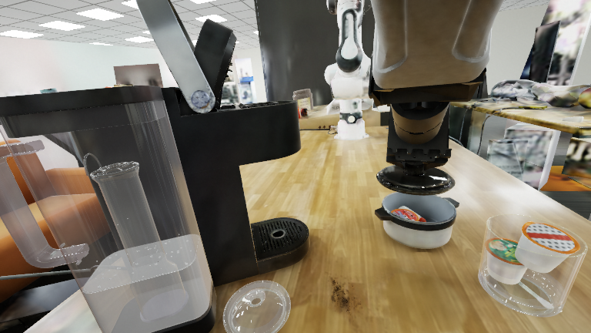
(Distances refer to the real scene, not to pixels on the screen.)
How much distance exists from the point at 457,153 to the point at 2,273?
7.122 feet

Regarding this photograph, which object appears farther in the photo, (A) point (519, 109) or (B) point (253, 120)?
(A) point (519, 109)

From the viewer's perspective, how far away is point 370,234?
470 millimetres

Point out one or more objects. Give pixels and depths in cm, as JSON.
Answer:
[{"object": "drip tray", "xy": [281, 252], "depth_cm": 39.9}, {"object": "clear lid", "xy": [265, 314], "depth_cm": 30.9}, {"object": "black pot lid", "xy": [427, 186], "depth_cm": 36.2}]

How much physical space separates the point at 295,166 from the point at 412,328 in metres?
0.668

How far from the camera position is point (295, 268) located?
0.402m

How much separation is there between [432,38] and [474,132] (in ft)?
7.261

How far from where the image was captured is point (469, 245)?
1.361 feet

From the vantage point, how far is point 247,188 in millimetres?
754

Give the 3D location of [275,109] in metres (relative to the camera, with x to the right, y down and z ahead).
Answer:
(-0.028, -0.079, 0.322)

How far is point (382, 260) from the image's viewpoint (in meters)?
0.400

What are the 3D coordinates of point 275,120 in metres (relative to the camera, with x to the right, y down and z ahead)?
(-0.029, -0.064, 0.327)

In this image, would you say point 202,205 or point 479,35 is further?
point 202,205

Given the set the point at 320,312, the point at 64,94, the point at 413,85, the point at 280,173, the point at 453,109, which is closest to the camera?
the point at 413,85

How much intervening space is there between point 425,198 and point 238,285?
1.326 feet

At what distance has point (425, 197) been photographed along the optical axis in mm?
491

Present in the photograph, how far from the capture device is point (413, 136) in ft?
0.952

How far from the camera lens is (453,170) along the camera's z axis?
0.730 meters
